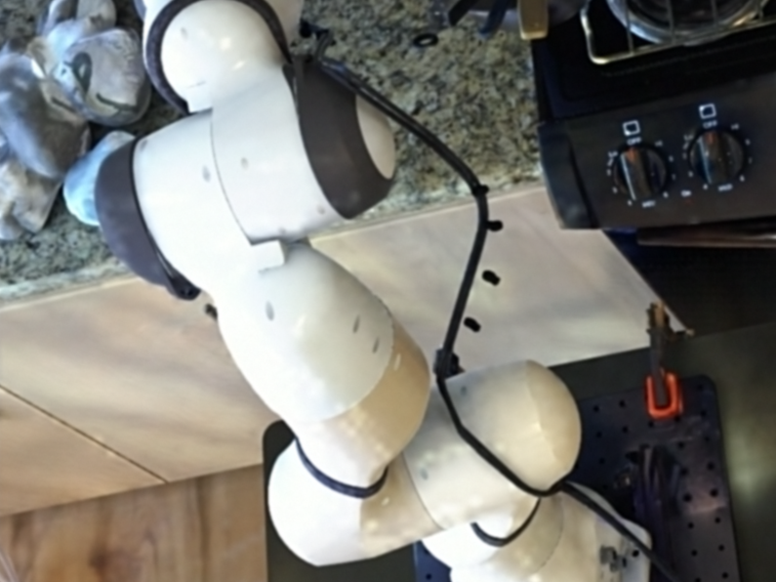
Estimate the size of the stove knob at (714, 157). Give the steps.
Real size ≈ 5.1 cm
Opposite edges: (698, 174), (735, 137)
Apparent size = sqrt((735 - 698)^2 + (174 - 137)^2) = 52 px
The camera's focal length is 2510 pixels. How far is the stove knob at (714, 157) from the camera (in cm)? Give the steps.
Distance = focal length * real size / apparent size = 2510 * 5.1 / 52 = 246.2 cm
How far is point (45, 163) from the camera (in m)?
2.536
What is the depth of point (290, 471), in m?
1.947
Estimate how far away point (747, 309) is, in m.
2.780
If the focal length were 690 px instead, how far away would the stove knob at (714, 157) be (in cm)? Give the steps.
Distance = focal length * real size / apparent size = 690 * 5.1 / 52 = 67.7 cm
